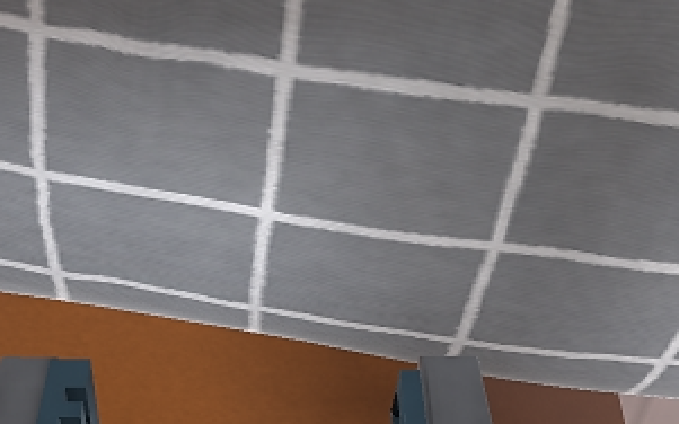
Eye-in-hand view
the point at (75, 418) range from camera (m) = 0.115
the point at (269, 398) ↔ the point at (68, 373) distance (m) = 0.580
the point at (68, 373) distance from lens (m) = 0.120
